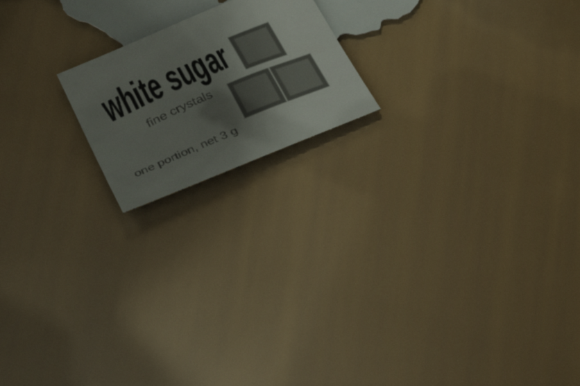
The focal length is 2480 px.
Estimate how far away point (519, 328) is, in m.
0.475
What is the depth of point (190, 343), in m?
0.480
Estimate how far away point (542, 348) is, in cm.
47.3
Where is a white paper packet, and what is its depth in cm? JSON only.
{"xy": [147, 141], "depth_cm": 50.1}
